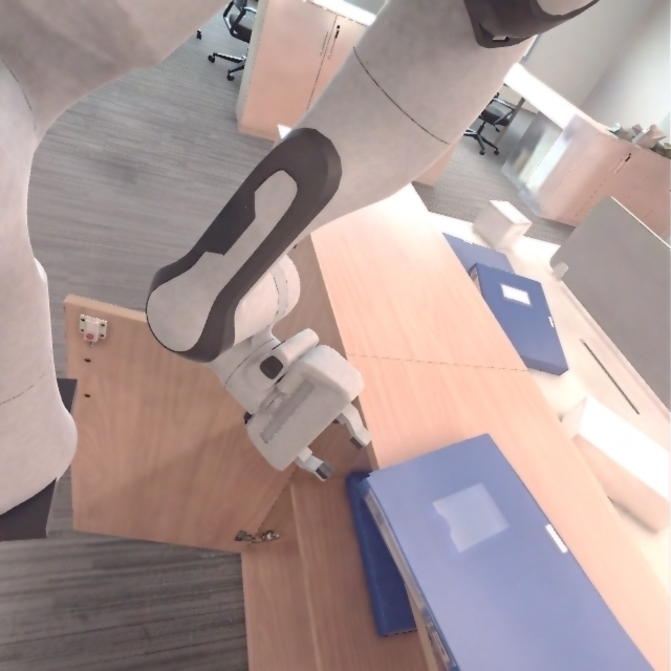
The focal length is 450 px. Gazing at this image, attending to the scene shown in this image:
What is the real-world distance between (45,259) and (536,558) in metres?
1.991

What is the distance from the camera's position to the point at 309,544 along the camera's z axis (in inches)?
36.00

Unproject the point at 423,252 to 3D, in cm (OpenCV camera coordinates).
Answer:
(21.5, -20.5, 109.6)

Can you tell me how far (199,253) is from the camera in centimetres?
38.8

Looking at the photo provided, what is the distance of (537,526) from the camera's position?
585mm

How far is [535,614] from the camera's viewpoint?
1.641 feet

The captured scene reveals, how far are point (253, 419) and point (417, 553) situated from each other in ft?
0.836

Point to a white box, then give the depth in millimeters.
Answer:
(500,221), 1612 millimeters

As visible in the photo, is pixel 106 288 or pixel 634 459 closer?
pixel 634 459

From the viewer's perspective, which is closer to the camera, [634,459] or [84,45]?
[84,45]

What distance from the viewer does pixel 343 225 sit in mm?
1041

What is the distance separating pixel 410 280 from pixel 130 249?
61.04 inches

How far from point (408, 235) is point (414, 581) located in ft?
2.742

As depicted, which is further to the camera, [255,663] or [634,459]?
[255,663]

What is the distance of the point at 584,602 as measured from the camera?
1.746 feet

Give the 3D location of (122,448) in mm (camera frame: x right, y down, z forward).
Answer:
(-426, 225, 891)

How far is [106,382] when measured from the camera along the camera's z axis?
29.62 inches

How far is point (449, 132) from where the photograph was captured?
341 millimetres

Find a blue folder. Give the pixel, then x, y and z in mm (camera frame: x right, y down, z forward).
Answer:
(471, 601), at (148, 289, 486)
